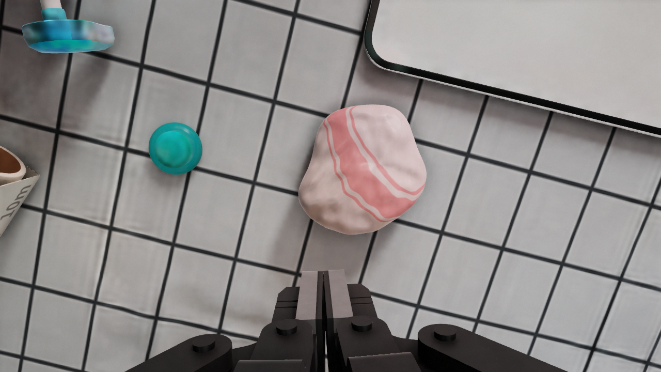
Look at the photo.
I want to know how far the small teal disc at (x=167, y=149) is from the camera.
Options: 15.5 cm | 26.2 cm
26.2 cm
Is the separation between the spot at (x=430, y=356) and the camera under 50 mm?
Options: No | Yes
No
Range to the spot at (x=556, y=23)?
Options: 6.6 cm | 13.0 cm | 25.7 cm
25.7 cm
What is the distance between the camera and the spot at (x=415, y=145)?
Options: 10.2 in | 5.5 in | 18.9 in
10.2 in
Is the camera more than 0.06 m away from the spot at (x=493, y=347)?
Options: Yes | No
Yes
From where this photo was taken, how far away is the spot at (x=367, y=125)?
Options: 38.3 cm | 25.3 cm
25.3 cm
